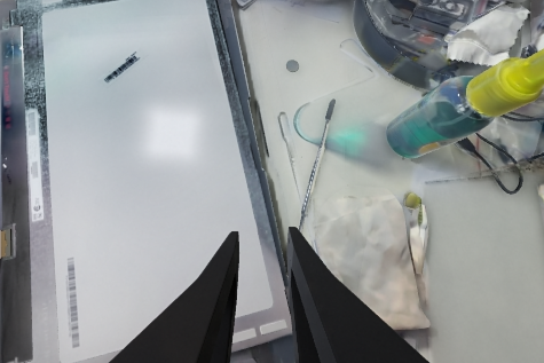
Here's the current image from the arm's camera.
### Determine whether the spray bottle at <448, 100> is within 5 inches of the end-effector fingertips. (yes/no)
no

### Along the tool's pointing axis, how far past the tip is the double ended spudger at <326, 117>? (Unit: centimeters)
Still 18.4 centimeters.

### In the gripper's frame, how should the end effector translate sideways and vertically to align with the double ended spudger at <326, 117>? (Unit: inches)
It's 2.5 inches right and 0.7 inches down in the gripper's frame.

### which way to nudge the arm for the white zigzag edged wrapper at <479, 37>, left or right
Hmm, right.

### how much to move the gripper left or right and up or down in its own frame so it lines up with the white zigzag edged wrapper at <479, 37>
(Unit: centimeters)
Aligning the claw with the white zigzag edged wrapper at <479, 37> in the gripper's own frame takes 18.3 centimeters right and 6.0 centimeters up.

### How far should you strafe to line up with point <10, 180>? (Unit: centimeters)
Around 21.5 centimeters left.

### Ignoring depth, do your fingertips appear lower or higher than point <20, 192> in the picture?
The fingertips are lower in the picture.

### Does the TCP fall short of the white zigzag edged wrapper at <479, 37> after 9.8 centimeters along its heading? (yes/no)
yes

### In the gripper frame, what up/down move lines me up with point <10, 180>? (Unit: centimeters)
The up/down move of the end effector in its own frame that lines it up with point <10, 180> is 5.0 centimeters down.

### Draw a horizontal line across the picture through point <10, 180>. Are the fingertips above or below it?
The fingertips appear below point <10, 180> in the picture.

